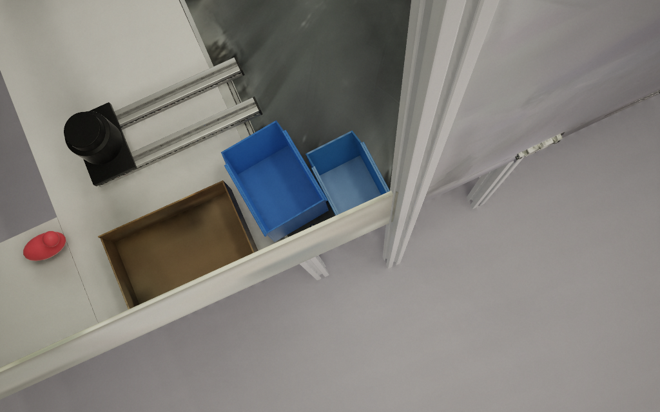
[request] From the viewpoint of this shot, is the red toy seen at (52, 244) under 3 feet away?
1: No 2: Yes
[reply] 1: No
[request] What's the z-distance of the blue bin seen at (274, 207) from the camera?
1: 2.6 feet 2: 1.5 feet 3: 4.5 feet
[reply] 3: 4.5 feet
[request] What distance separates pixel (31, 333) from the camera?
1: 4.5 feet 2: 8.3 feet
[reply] 1: 4.5 feet
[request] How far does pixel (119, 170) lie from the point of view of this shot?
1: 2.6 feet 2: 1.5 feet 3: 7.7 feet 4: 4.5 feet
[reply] 4: 4.5 feet
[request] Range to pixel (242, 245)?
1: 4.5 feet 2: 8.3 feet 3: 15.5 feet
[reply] 1: 4.5 feet
